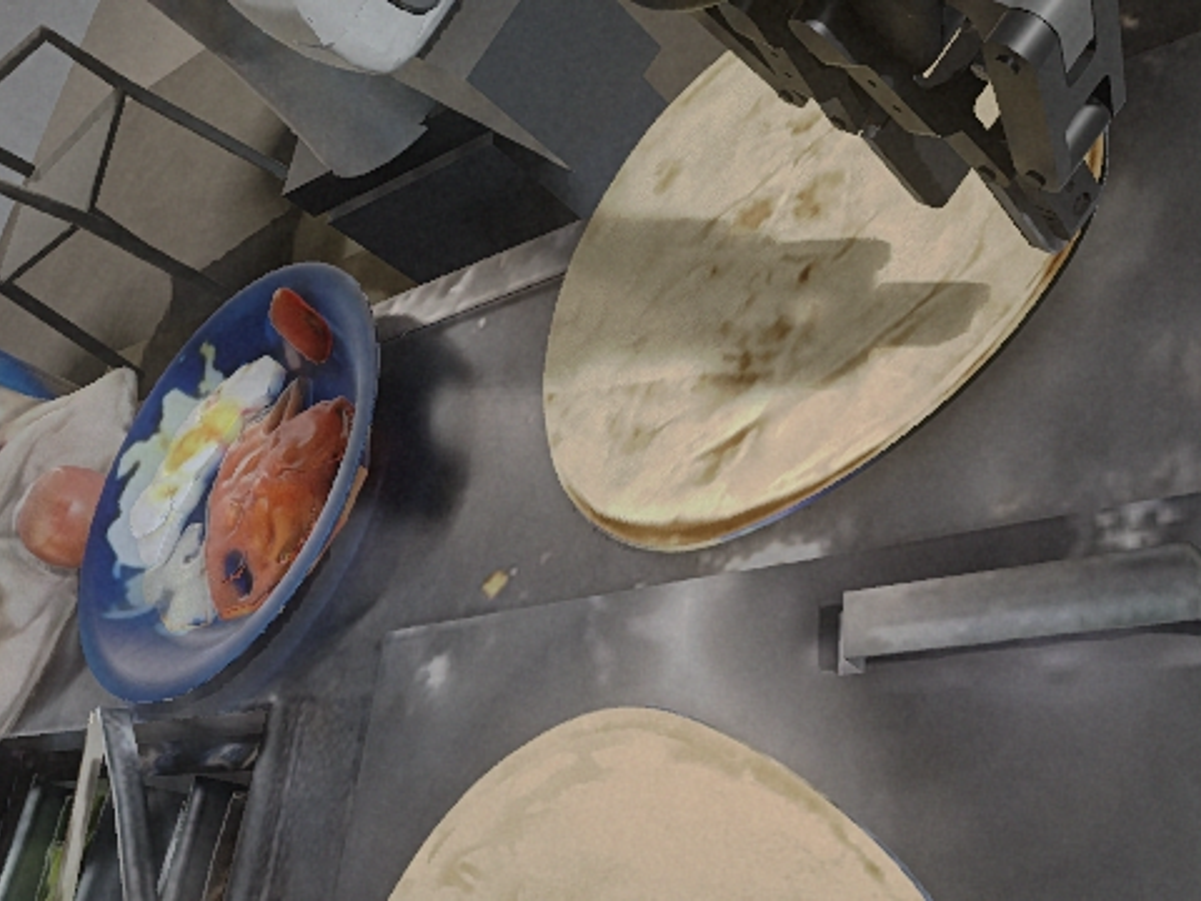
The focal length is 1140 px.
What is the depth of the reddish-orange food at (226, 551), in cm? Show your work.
Physical size: about 3.8 cm
Edges: (226, 508), (226, 580)
Size in pixels = 580 - 508 = 72 px
Depth = focal length * physical size / size in pixels = 1140 * 3.8 / 72 = 60.2 cm
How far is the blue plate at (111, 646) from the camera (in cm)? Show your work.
Physical size: about 23.6 cm
Edges: (122, 698), (337, 267)
Size in pixels = sqrt((337 - 122)^2 + (698 - 267)^2) = 482 px
Depth = focal length * physical size / size in pixels = 1140 * 23.6 / 482 = 55.8 cm
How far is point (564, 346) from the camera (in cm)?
49.3
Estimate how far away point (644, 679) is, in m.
0.396
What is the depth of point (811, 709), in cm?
35.1
